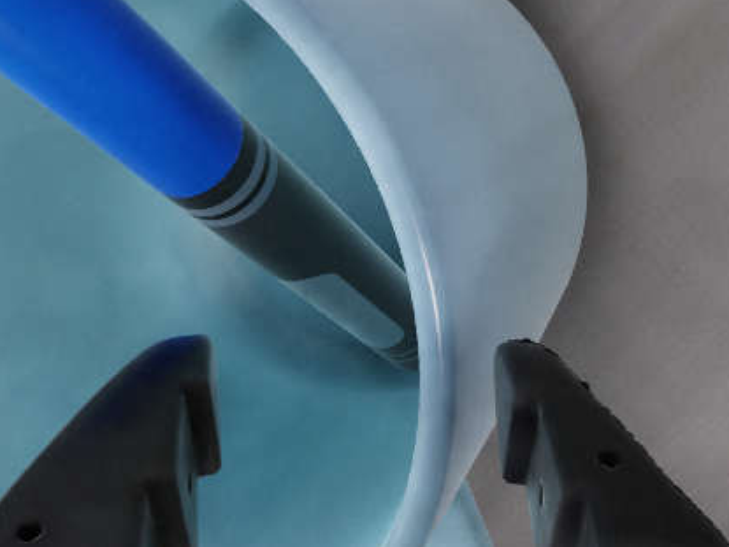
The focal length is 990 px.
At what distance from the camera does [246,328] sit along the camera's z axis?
215mm

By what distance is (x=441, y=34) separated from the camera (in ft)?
0.382

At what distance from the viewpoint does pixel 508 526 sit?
0.216 meters

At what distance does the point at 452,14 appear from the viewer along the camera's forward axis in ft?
0.420

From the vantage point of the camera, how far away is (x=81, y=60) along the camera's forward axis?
9.4 cm

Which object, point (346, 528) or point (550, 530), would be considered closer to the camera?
point (550, 530)

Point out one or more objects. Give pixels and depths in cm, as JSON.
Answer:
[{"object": "blue capped marker", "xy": [373, 303], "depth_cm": 16.4}]

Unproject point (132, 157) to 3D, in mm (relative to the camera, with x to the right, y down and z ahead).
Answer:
(-26, -13, 110)

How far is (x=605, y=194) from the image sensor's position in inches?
7.55

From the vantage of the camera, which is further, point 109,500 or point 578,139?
point 578,139

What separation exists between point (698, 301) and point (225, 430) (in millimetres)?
93

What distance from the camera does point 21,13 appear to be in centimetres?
8.7

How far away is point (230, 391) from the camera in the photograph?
0.638 ft

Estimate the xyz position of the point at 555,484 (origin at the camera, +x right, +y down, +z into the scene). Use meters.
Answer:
(0.013, 0.015, 0.069)

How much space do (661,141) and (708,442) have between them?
6.0 centimetres
